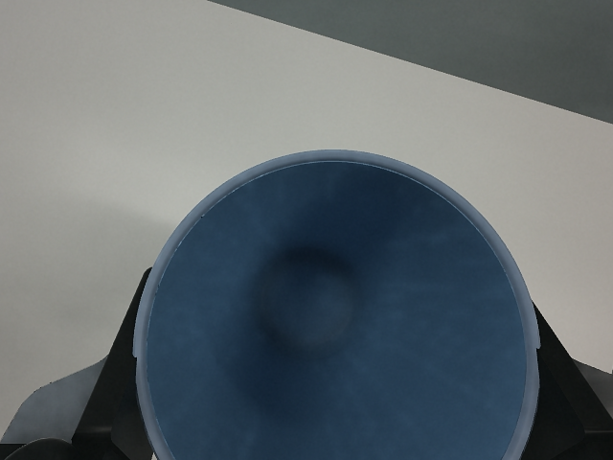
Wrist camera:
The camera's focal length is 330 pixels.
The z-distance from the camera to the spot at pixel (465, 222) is 3 inches.
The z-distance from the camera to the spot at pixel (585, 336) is 12 inches.
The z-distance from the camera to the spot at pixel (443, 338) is 4 inches.
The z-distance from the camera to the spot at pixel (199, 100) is 12 inches.
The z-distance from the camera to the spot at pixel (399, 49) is 45 inches.
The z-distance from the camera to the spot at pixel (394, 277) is 5 inches.
